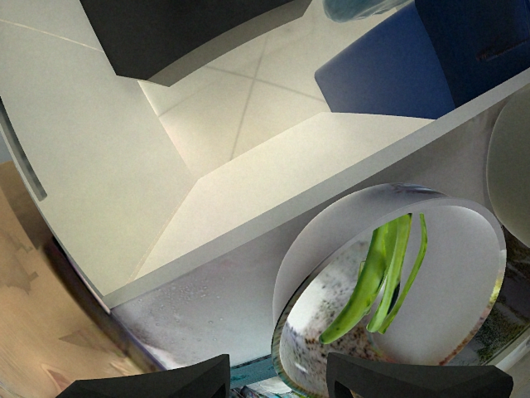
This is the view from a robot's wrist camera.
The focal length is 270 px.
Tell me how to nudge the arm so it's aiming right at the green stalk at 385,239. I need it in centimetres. right: 6.2cm, up: 5.1cm
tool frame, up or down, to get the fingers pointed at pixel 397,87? up
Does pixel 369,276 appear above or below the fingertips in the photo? above
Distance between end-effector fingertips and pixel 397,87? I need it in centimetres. 42.5cm
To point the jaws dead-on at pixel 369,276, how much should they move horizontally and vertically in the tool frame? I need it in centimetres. right: 5.4cm, up: 3.0cm
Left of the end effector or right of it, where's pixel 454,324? right
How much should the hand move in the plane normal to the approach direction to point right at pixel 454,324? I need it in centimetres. right: 14.1cm, down: 2.3cm
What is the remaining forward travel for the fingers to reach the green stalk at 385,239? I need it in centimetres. 3.9cm
